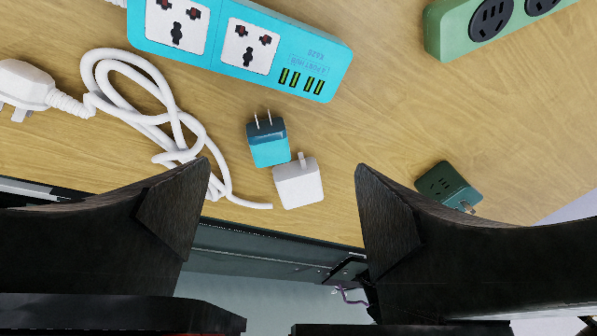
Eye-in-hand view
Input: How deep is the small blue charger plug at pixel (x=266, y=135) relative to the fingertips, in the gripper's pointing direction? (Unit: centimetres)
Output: 7.5 centimetres.
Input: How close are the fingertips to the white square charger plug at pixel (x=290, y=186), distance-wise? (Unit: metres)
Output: 0.160 metres.
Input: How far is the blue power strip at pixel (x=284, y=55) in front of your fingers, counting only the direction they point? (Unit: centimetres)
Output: 9.5 centimetres.
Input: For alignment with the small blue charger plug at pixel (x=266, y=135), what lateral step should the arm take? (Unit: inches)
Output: Left 0.9 inches.
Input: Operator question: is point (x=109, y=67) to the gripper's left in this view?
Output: Yes.
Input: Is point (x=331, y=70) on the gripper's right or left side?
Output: Right.
